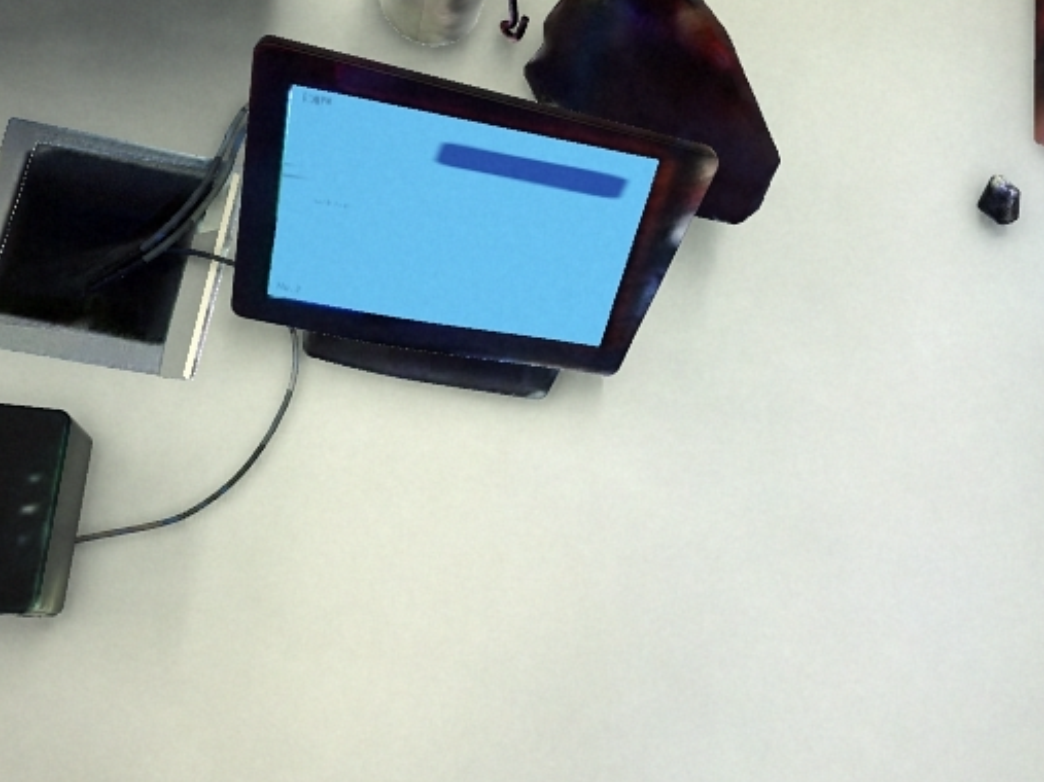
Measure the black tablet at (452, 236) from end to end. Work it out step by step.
Physical span ≈ 26.1 cm
Edges: (243, 184), (658, 288)
Span in the image = √((658 - 243)² + (288 - 184)²) = 428 px
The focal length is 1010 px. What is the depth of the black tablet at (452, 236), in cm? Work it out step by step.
Depth = focal length · physical span / span in the image = 1010 · 26.1 / 428 = 61.6 cm
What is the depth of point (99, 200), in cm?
69.4
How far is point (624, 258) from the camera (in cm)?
63.0
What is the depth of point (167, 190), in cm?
70.6
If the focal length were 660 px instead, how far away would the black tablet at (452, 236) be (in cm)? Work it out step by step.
Depth = focal length · physical span / span in the image = 660 · 26.1 / 428 = 40.2 cm
